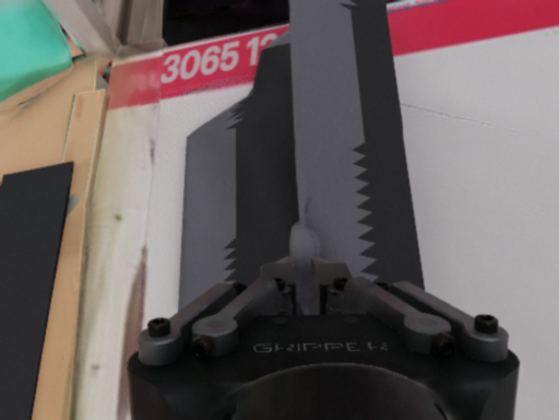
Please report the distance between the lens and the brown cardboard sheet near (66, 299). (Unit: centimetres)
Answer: 42.2 centimetres
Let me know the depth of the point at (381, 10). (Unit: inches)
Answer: 14.6 inches
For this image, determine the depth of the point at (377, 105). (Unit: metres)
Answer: 0.320 metres
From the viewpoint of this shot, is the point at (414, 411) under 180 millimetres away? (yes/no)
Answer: yes
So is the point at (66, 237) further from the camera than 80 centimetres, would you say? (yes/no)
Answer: no
